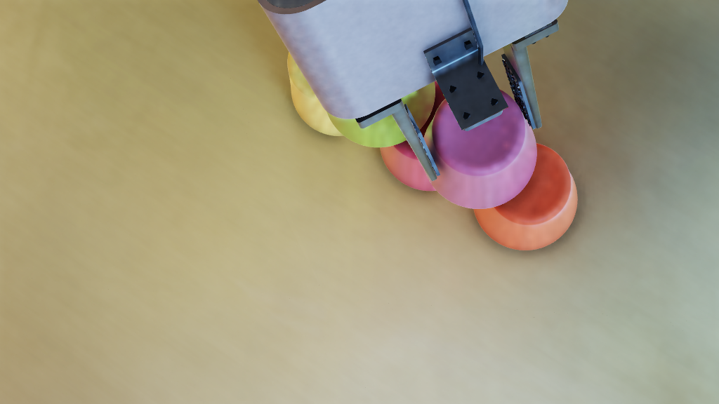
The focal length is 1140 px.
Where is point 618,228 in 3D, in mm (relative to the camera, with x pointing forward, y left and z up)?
(825, -187, -19)

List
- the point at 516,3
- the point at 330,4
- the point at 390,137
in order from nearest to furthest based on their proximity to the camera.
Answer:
the point at 330,4 → the point at 516,3 → the point at 390,137

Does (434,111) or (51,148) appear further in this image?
(51,148)

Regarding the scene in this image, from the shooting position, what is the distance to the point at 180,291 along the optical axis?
85.4cm

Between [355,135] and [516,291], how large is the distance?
17.5 cm

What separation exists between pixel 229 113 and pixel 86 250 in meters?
0.15

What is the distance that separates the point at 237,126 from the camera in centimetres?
86.5

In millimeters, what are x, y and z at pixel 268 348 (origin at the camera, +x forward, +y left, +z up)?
(841, 67, -108)

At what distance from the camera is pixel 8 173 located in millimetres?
880

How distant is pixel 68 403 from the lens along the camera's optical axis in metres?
0.85

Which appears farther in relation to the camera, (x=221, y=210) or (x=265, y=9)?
(x=221, y=210)

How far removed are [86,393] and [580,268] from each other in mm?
377

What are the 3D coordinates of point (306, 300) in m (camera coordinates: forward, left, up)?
(0.842, 0.039, -0.073)

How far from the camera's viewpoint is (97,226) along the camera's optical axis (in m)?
0.87

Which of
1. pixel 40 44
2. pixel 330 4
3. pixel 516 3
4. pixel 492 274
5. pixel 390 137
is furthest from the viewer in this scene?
pixel 40 44

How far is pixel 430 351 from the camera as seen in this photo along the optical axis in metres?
0.83

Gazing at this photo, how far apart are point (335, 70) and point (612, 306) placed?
1.116 ft

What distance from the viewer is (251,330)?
0.84 m

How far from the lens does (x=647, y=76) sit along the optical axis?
837mm

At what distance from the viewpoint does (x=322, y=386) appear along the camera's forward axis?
2.733 feet

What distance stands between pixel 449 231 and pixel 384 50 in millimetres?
283

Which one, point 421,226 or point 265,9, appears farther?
point 421,226

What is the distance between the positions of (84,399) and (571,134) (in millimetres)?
411
